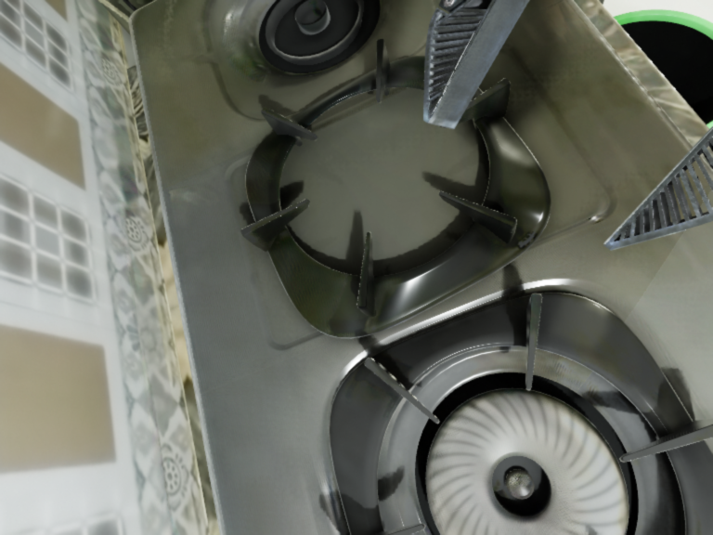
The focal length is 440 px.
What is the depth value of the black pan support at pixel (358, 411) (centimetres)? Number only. 29.6
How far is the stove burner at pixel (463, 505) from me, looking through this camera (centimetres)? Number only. 27.0
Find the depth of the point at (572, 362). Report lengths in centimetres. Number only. 28.6
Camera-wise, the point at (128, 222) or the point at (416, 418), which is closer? point at (416, 418)
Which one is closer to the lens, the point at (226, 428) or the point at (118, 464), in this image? point at (226, 428)
